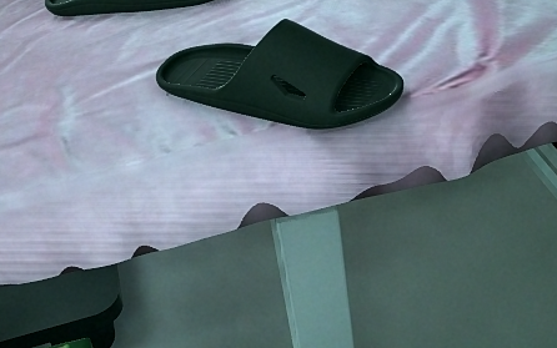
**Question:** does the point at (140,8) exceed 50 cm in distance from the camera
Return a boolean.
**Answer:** True

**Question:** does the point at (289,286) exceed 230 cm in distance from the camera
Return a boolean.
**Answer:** False

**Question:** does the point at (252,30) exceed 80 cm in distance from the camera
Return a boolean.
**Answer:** True

